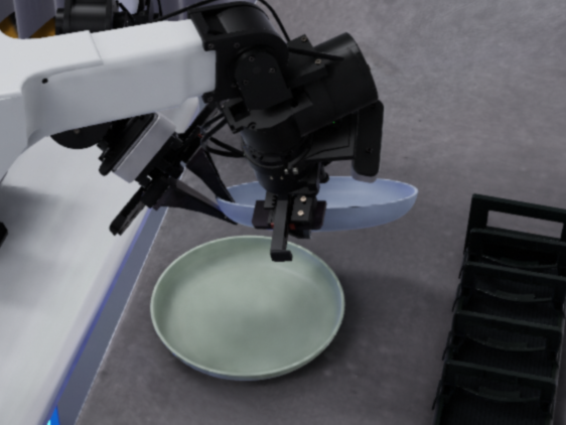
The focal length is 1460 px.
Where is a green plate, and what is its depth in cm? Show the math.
Position in the image: (252, 312)
Endpoints: (150, 308), (344, 308)
Size in pixels = 344 - 150 = 194 px
Physical size ~ 19.8 cm
Depth = focal length * physical size / size in pixels = 1460 * 19.8 / 194 = 149.0 cm
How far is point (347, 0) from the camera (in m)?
1.944
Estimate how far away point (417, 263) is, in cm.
156.2
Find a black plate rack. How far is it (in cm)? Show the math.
Position in the image: (519, 367)
Endpoints: (452, 308), (563, 327)
Size in pixels = sqrt((563 - 452)**2 + (327 - 308)**2) = 113 px
Physical size ~ 11.3 cm
Depth = focal length * physical size / size in pixels = 1460 * 11.3 / 113 = 146.0 cm
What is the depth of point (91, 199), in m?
1.633
